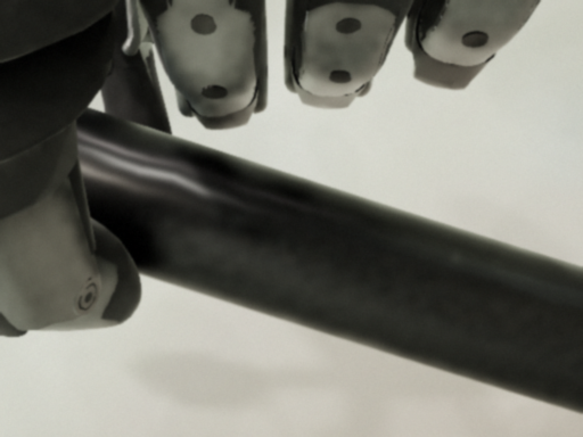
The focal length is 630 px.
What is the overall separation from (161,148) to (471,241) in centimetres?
4.6

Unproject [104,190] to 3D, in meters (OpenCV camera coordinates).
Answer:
(-0.025, -0.004, 0.085)

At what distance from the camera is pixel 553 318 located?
87mm

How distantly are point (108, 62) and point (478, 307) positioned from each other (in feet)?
0.220

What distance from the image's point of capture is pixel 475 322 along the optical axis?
8.7 centimetres

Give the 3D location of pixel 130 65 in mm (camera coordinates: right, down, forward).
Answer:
(-27, -25, 105)

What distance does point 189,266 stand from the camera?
0.088 m

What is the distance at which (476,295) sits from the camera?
8.7cm

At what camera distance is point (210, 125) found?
8.8 centimetres

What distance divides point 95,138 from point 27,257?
3.5 cm

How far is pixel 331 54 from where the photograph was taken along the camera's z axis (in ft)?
0.221

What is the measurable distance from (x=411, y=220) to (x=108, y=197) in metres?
0.042

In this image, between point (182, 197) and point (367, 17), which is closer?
point (367, 17)

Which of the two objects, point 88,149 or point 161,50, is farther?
point 88,149

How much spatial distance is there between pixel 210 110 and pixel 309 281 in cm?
2.6

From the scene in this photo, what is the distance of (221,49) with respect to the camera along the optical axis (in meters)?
0.063

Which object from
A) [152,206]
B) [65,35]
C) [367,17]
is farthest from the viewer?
[152,206]

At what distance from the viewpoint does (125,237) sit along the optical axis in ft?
0.284

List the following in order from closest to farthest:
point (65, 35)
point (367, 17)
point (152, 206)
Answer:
point (65, 35), point (367, 17), point (152, 206)

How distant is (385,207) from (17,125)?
68mm

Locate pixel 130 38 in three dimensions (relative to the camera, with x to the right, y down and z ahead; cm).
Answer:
(-2.6, -2.9, 10.2)

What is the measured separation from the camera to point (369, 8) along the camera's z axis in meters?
0.059

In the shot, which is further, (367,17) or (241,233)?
(241,233)
